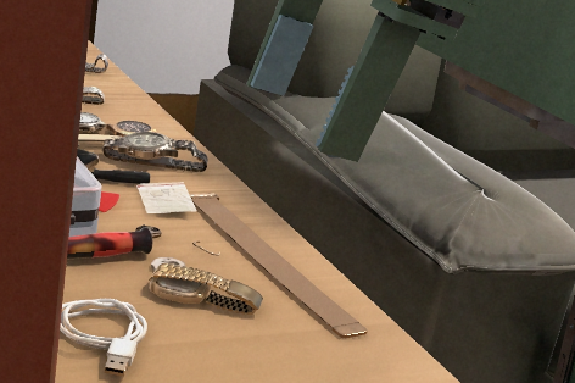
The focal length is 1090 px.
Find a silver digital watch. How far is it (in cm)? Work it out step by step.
Location: (151, 149)
Edges: (103, 142), (206, 156)
Apparent span = √((206 − 103)² + (156 − 142)²) = 104 px
True span ≈ 9.4 cm
Distance from the camera = focal length × true span / apparent span = 1090 × 9.4 / 104 = 98.5 cm
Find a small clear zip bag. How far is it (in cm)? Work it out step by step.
Location: (160, 199)
Edges: (141, 198), (189, 196)
Apparent span = √((189 − 141)² + (198 − 196)²) = 48 px
True span ≈ 4.0 cm
Distance from the camera = focal length × true span / apparent span = 1090 × 4.0 / 48 = 90.8 cm
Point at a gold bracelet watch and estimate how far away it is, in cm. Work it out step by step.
Location: (188, 290)
Edges: (151, 277), (261, 301)
Apparent span = √((261 − 151)² + (301 − 277)²) = 113 px
True span ≈ 7.7 cm
Distance from the camera = focal length × true span / apparent span = 1090 × 7.7 / 113 = 74.3 cm
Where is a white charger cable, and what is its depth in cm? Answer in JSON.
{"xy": [124, 357], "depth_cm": 64.2}
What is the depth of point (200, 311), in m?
0.725
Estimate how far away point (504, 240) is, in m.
1.623
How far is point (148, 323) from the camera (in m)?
0.700
